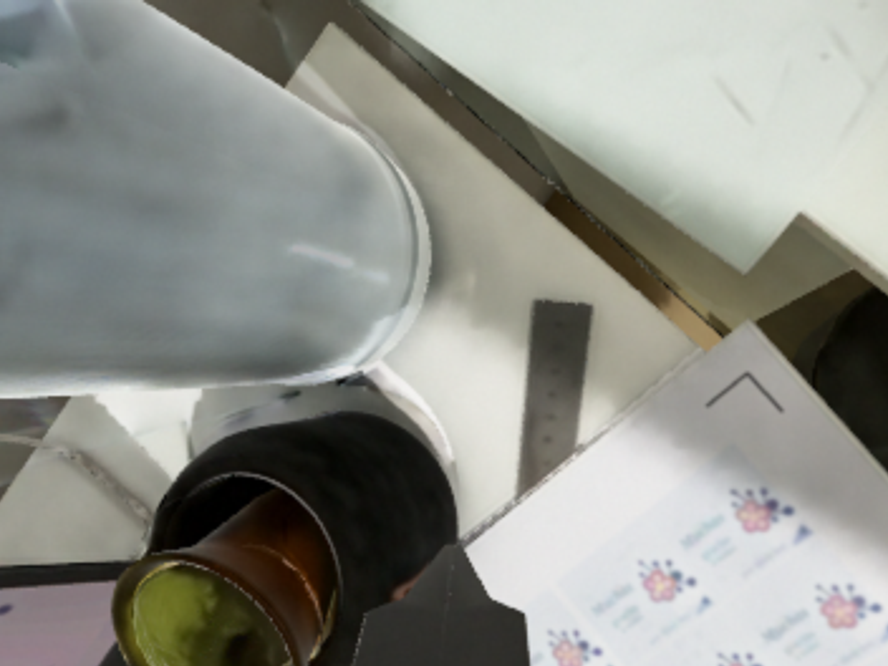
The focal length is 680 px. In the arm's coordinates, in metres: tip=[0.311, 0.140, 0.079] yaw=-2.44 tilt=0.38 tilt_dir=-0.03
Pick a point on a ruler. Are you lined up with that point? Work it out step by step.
Ruler: pixel (566, 339)
Going straight down, the gripper lands at: (569, 452)
Offset right in the image ≈ -0.002 m
Offset up in the image ≈ 0.049 m
Image right, in the arm's axes = (cos(yaw), sin(yaw)) = (cos(-2.44), sin(-2.44)) = (-0.764, -0.645)
Image up, in the arm's axes = (-sin(yaw), cos(yaw)) = (0.645, -0.764)
Move = offset right * image right + offset up * image up = -0.002 * (-0.764, -0.645) + 0.049 * (0.645, -0.764) = (0.033, -0.036) m
New position = tip + move = (0.311, 0.140) + (0.033, -0.036) = (0.344, 0.104) m
Length of the move = sqrt(0.033^2 + (-0.036)^2) = 0.049 m
Lined up (within 0.02 m)? 0.049 >= 0.02, so no
